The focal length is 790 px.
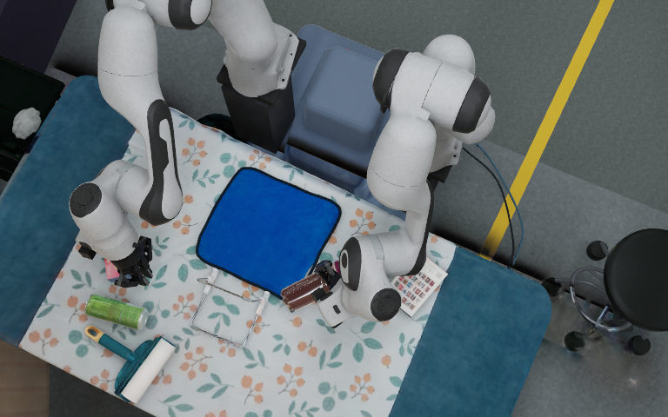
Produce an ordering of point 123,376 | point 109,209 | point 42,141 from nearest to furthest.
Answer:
point 109,209 → point 123,376 → point 42,141

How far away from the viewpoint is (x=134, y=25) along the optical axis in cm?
142.9

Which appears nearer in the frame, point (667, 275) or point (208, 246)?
point (208, 246)

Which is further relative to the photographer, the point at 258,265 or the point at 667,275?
the point at 667,275

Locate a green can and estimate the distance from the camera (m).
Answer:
(101, 304), 1.929 m

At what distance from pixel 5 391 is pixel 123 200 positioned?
1057mm

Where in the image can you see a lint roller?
(140,360)

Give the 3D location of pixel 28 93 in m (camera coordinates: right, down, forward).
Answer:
(-0.859, -0.324, 2.217)

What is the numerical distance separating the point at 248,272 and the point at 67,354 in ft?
1.594

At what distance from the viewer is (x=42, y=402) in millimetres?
2567

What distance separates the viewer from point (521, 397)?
8.716ft

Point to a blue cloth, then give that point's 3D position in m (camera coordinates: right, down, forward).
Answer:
[279, 240], at (-0.140, 0.081, 2.027)

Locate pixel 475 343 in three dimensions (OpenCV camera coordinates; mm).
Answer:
(352, 337, 1967)

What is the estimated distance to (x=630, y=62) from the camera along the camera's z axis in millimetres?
2980

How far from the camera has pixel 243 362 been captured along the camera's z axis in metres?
1.949

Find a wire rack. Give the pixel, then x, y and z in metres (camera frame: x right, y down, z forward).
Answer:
[212,278], at (-0.303, 0.175, 1.975)

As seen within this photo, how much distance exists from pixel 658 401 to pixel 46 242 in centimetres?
201.6

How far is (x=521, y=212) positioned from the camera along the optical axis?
282.5 centimetres

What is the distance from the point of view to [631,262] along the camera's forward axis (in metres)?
2.278

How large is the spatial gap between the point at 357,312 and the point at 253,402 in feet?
1.527

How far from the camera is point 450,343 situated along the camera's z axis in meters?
1.967
